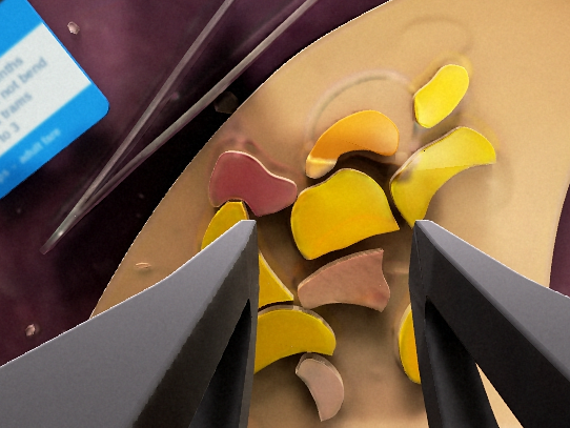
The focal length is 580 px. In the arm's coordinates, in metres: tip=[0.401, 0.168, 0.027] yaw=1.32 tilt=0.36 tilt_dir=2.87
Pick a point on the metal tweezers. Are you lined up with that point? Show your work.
Metal tweezers: pixel (101, 182)
Where the gripper would land: (327, 208)
Offset right in the image ≈ -0.056 m
Offset up in the image ≈ 0.005 m
Image right, in the arm's axes = (cos(yaw), sin(yaw)) = (cos(1.32), sin(1.32)) = (0.248, 0.969)
Image up, in the arm's axes = (-sin(yaw), cos(yaw)) = (-0.969, 0.248)
Move = offset right × image right + offset up × image up = -0.056 × (0.248, 0.969) + 0.005 × (-0.969, 0.248) = (-0.019, -0.053) m
New position = tip + move = (0.401, 0.168) + (-0.019, -0.053) = (0.382, 0.115) m
Distance to move = √((-0.019)² + (-0.053)²) = 0.056 m
Lined up (within 0.02 m)? 0.056 ≥ 0.02, so no
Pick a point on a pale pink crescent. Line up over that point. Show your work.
Pale pink crescent: pixel (322, 374)
Where the gripper would land: (327, 208)
Offset right in the image ≈ -0.001 m
Offset up in the image ≈ -0.044 m
Image right, in the arm's axes = (cos(yaw), sin(yaw)) = (cos(1.32), sin(1.32)) = (0.248, 0.969)
Image up, in the arm's axes = (-sin(yaw), cos(yaw)) = (-0.969, 0.248)
Move = offset right × image right + offset up × image up = -0.001 × (0.248, 0.969) + (-0.044) × (-0.969, 0.248) = (0.042, -0.012) m
New position = tip + move = (0.401, 0.168) + (0.042, -0.012) = (0.443, 0.156) m
Distance to move = √(0.042² + (-0.012)²) = 0.044 m
Already lined up (within 0.02 m)? 0.044 ≥ 0.02, so no
